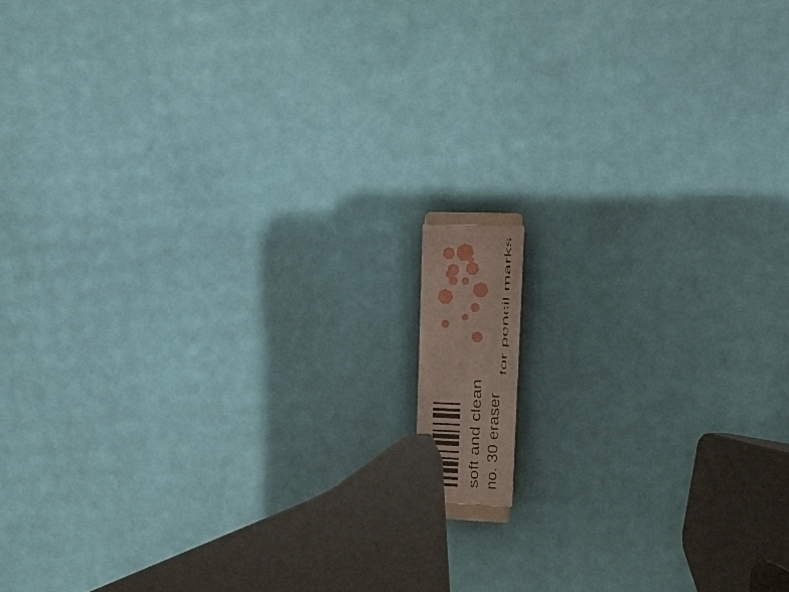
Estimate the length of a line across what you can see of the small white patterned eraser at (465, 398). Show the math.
Real span ~ 5.1 cm
Edges: (460, 519), (474, 212)
Span in pixels = sqrt((474 - 460)**2 + (519 - 212)**2) = 307 px
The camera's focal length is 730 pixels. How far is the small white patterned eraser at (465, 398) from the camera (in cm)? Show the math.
Distance from the camera = focal length * real span / span in pixels = 730 * 5.1 / 307 = 12.1 cm
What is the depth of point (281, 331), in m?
0.132
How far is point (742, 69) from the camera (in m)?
0.118
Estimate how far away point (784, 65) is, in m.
0.118
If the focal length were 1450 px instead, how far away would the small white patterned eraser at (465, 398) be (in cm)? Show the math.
Distance from the camera = focal length * real span / span in pixels = 1450 * 5.1 / 307 = 24.1 cm
